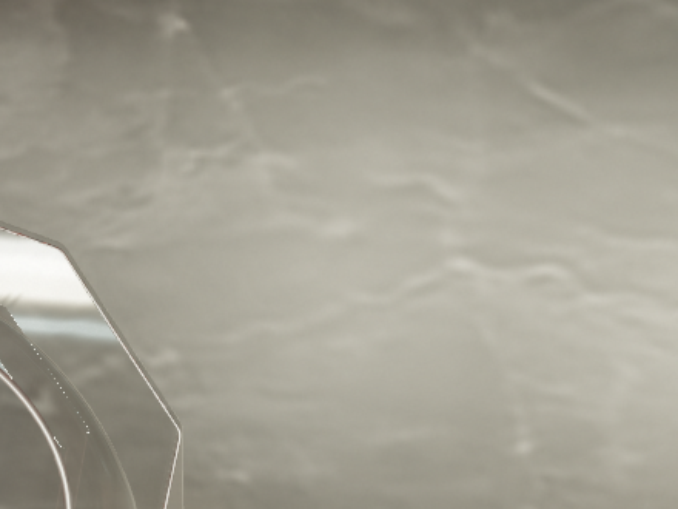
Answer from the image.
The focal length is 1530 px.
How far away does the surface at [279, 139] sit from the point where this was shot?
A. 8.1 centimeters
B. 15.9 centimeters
B. 15.9 centimeters
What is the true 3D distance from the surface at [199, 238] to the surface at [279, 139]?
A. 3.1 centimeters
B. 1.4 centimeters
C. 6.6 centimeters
B. 1.4 centimeters
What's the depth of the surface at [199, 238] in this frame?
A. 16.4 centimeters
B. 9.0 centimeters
A. 16.4 centimeters
